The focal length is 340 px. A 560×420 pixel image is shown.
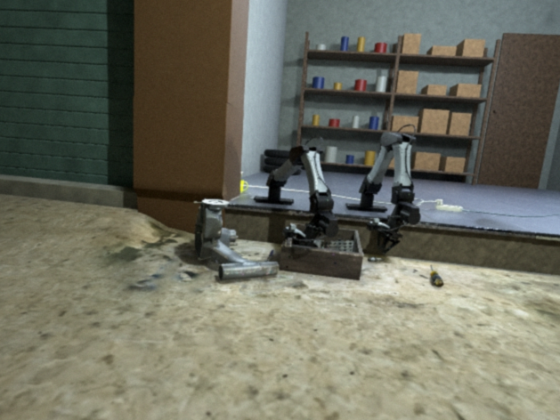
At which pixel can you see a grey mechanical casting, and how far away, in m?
(207,220), 1.187 m

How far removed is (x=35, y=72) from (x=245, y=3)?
1.149 metres

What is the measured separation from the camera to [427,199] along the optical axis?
2.376m

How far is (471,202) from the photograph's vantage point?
2417 mm

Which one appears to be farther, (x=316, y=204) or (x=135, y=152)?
(x=135, y=152)

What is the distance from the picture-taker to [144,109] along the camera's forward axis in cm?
154.3

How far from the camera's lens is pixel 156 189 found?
159.6 cm

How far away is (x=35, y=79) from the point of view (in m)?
1.779

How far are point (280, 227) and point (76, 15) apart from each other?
57.60 inches

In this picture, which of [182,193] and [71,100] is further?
[71,100]

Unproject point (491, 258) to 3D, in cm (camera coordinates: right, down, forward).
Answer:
(93.6, 21.5, 150.1)

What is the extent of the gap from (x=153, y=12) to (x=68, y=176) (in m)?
0.978

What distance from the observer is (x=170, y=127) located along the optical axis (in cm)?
153.9

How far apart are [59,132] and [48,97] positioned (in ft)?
0.598

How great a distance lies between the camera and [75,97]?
176.8 cm

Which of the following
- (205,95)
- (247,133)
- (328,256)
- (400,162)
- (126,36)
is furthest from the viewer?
(247,133)

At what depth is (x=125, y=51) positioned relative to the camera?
169.7 cm

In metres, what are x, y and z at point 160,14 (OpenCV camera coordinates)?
(-0.513, -0.840, 1.467)
